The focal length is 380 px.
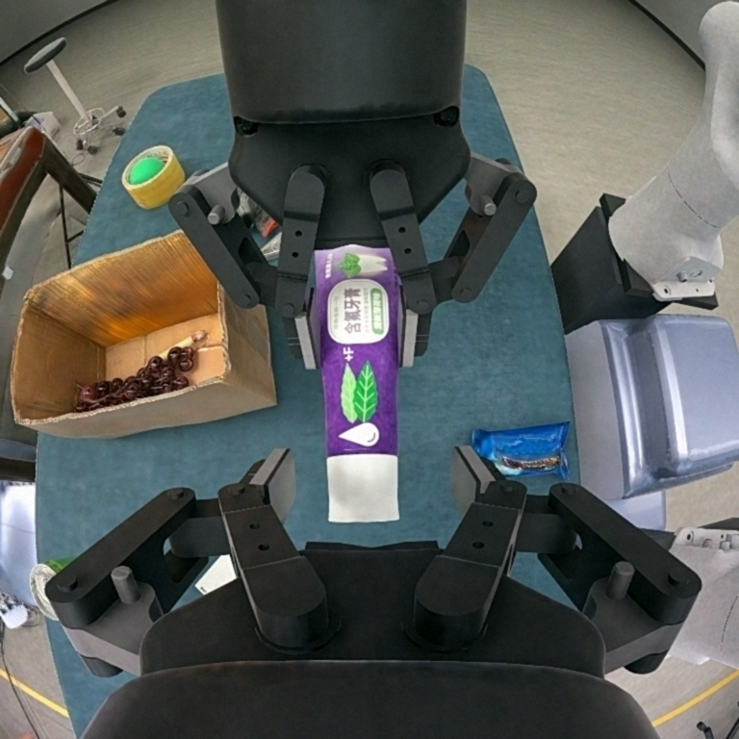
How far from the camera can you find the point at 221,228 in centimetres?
13.2

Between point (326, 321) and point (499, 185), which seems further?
point (326, 321)

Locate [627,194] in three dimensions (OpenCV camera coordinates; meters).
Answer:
(1.258, -0.851, 1.414)

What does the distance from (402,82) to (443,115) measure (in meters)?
0.032

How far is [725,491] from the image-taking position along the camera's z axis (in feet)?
3.399

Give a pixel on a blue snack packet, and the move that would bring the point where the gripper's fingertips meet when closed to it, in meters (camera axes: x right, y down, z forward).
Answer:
(540, 456), offset (0.170, 0.046, 0.198)

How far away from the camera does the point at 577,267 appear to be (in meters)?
0.560

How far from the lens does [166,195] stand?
0.474 m

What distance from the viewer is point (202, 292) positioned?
1.210 feet

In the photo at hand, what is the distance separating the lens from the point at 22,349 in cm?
26.3

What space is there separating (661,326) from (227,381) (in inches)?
20.27

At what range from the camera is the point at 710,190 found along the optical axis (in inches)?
10.48

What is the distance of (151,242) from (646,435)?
615mm

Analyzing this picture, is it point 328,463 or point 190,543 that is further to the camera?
point 328,463

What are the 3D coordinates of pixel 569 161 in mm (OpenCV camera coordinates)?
(958, -999, 1457)

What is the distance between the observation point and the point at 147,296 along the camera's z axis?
34.1 centimetres

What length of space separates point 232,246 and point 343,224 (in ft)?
0.149
